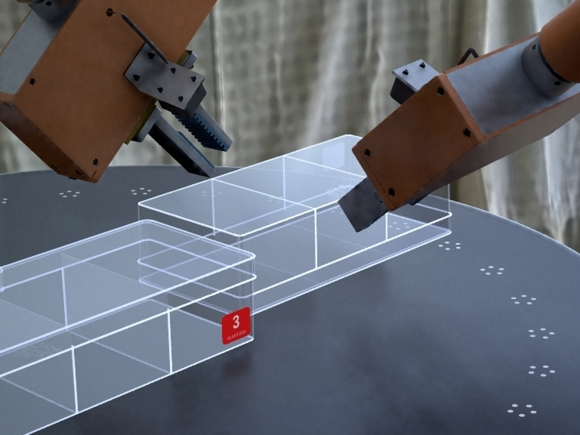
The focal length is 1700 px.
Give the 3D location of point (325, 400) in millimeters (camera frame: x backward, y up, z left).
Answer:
(-942, -101, -20)

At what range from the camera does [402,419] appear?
91.7cm

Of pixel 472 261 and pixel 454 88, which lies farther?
pixel 472 261

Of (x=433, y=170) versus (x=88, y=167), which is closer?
(x=433, y=170)

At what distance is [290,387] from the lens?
3.144 feet

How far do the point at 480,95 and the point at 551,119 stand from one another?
91 millimetres

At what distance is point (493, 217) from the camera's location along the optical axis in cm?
122.2

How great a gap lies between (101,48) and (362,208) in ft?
0.63

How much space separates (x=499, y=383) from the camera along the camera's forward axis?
0.96 m

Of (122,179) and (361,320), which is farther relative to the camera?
(122,179)

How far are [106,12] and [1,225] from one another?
22.6cm

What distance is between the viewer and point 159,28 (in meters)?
1.10

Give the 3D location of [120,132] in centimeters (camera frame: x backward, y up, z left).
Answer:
(-109.5, 5.5, 10.9)

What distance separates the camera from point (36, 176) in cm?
133.7

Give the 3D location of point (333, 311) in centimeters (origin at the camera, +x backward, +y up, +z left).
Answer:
(-106.3, -5.9, -2.7)

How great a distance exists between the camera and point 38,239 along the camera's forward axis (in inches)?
47.18

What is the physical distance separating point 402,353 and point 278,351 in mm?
73

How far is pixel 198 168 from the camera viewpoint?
1.17 metres

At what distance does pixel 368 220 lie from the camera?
105.7 centimetres

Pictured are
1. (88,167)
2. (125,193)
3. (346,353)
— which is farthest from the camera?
(125,193)

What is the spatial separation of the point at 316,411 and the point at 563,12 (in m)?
0.26

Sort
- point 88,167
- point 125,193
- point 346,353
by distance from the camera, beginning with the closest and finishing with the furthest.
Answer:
1. point 346,353
2. point 88,167
3. point 125,193

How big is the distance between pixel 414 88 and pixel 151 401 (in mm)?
246
